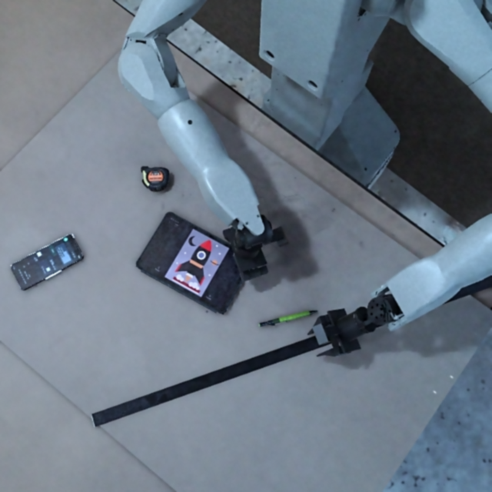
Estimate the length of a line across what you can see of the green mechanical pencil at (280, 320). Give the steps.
Real size ≈ 14.9 cm
Endpoints: (259, 326), (317, 311)
Apparent size = √((317 − 259)² + (326 − 311)²) = 60 px
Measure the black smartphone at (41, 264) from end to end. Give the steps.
Real size ≈ 17.5 cm
Endpoints: (15, 279), (78, 245)
Apparent size = √((78 − 15)² + (279 − 245)²) = 72 px
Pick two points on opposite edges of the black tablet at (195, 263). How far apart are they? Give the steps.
Real size ≈ 25.8 cm
Endpoints: (150, 238), (239, 287)
Apparent size = √((239 − 150)² + (287 − 238)²) = 102 px
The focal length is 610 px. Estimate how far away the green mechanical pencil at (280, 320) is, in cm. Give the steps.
Depth = focal length × real size ÷ apparent size = 610 × 14.9 ÷ 60 = 151.5 cm
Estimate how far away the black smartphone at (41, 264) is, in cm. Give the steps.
Depth = focal length × real size ÷ apparent size = 610 × 17.5 ÷ 72 = 148.3 cm
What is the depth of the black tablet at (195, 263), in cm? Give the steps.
Depth = focal length × real size ÷ apparent size = 610 × 25.8 ÷ 102 = 154.3 cm
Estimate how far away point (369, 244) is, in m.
1.57
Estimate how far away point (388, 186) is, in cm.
248.1
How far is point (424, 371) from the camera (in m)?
1.49
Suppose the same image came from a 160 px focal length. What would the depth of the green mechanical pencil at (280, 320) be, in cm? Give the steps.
Depth = focal length × real size ÷ apparent size = 160 × 14.9 ÷ 60 = 39.7 cm
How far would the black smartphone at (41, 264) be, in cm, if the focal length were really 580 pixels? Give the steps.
Depth = focal length × real size ÷ apparent size = 580 × 17.5 ÷ 72 = 141.0 cm
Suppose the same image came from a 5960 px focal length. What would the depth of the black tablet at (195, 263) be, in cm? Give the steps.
Depth = focal length × real size ÷ apparent size = 5960 × 25.8 ÷ 102 = 1507.5 cm
